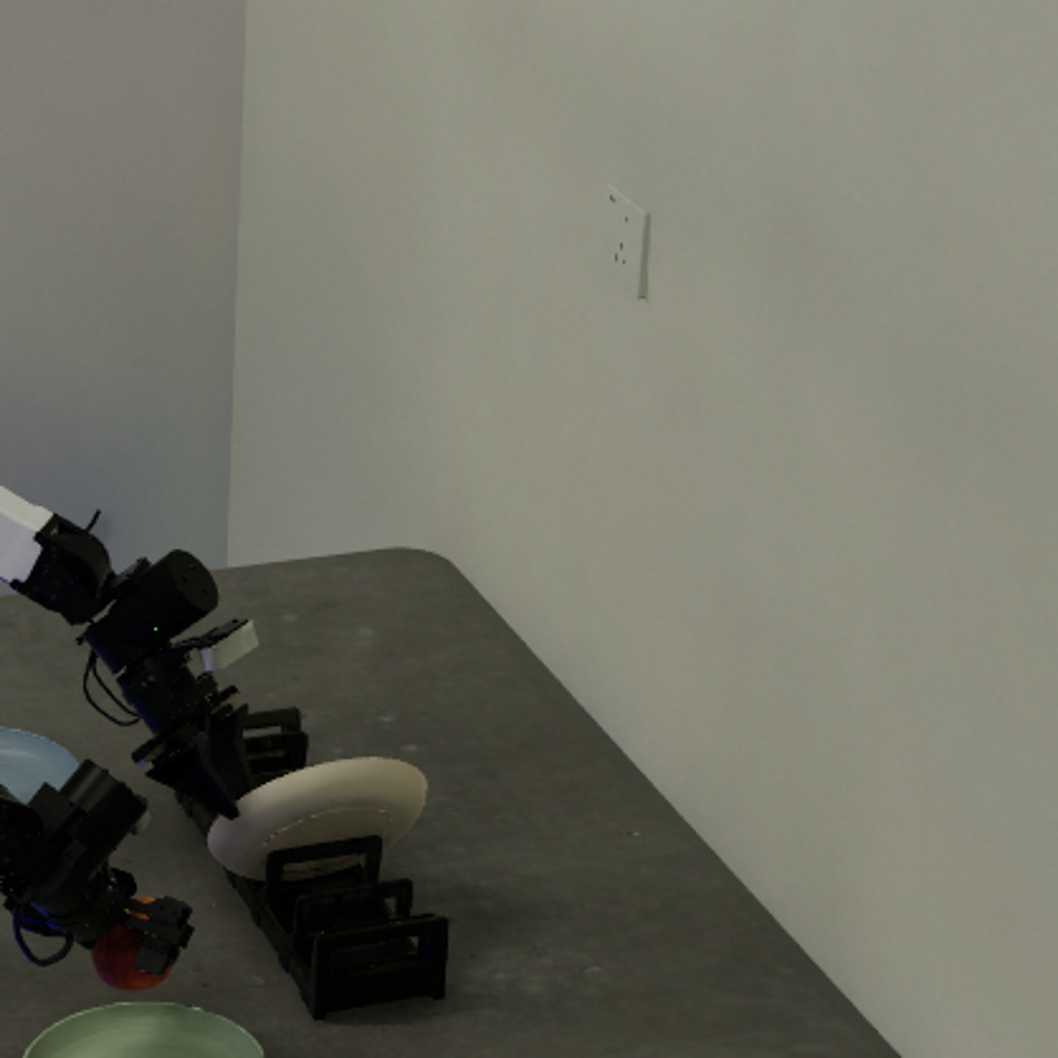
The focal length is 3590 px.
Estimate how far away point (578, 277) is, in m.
3.49
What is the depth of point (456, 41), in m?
3.71
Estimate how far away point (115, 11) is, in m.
4.23
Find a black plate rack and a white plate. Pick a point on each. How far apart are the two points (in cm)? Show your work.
Black plate rack: at (307, 930), depth ≈ 305.7 cm
White plate: at (330, 798), depth ≈ 305.7 cm
Gap in the image plane ≈ 11.4 cm
Depth gap = 305.7 - 305.7 = 0.0 cm
Straight-line distance = √(gap in the image plane² + depth gap²) = √(11.4² + 0.0²) = 11.4 cm
